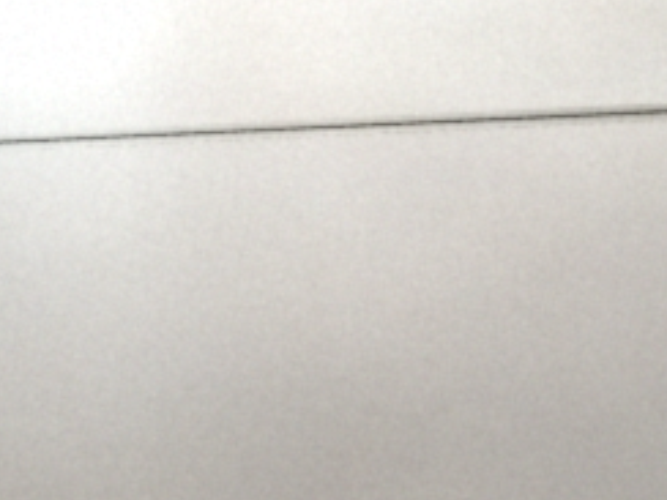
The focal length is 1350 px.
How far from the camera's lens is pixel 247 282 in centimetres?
48.5

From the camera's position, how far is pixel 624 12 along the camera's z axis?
0.690 metres

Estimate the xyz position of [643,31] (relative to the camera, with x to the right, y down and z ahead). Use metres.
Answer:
(0.156, -0.110, 0.666)

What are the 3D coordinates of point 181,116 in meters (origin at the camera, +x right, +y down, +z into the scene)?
(-0.068, -0.060, 0.610)

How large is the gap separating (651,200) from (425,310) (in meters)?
0.114

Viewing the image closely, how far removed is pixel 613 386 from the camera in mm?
418

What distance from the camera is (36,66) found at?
670 mm

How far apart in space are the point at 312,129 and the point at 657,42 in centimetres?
18.7

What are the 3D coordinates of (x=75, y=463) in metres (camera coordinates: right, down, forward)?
(-0.075, 0.062, 0.406)

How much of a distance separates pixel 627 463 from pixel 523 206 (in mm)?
154

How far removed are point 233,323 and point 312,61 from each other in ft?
0.746

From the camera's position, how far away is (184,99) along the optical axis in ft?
2.053

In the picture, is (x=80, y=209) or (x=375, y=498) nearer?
(x=375, y=498)

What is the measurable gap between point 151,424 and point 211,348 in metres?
0.041

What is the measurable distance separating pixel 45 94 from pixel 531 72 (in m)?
0.230

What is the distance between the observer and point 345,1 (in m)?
0.727

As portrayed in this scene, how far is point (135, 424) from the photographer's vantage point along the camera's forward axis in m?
0.419

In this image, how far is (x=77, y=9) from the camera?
73.8 centimetres

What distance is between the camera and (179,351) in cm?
45.1
